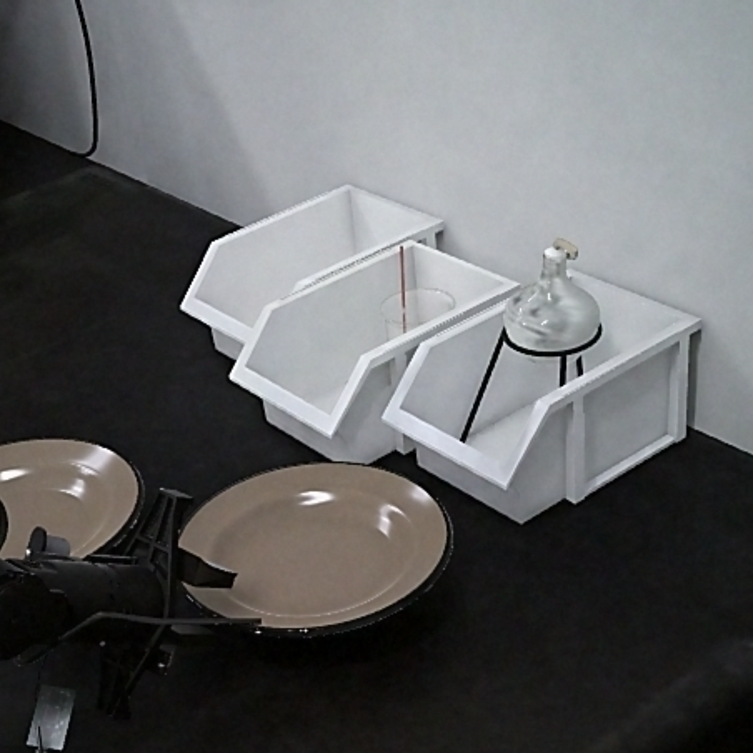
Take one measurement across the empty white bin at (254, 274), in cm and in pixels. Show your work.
Physical size ~ 25.2 cm
Edge pixels: (195, 317), (399, 203)
Apparent size = sqrt((399 - 195)**2 + (317 - 203)**2) = 234 px
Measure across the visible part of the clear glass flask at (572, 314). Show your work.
Physical size ~ 6.9 cm
Edge pixels: (531, 284), (596, 332)
Apparent size = sqrt((596 - 531)**2 + (332 - 284)**2) = 81 px
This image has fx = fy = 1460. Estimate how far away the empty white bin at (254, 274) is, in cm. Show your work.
Distance from the camera = focal length * physical size / apparent size = 1460 * 25.2 / 234 = 157.2 cm
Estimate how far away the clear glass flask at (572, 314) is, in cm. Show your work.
Distance from the camera = focal length * physical size / apparent size = 1460 * 6.9 / 81 = 124.4 cm
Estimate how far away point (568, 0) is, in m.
1.25
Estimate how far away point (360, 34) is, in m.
1.49
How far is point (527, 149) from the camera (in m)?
1.37
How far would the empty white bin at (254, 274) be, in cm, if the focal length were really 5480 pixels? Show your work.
Distance from the camera = focal length * physical size / apparent size = 5480 * 25.2 / 234 = 590.2 cm
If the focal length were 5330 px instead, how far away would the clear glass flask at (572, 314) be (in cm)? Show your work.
Distance from the camera = focal length * physical size / apparent size = 5330 * 6.9 / 81 = 454.0 cm
